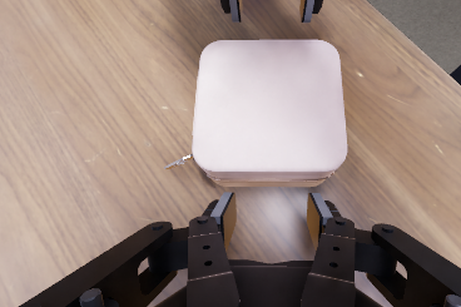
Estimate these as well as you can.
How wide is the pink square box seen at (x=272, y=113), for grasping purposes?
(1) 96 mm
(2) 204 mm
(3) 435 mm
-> 1
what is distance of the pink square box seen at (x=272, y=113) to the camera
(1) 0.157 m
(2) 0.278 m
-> 1
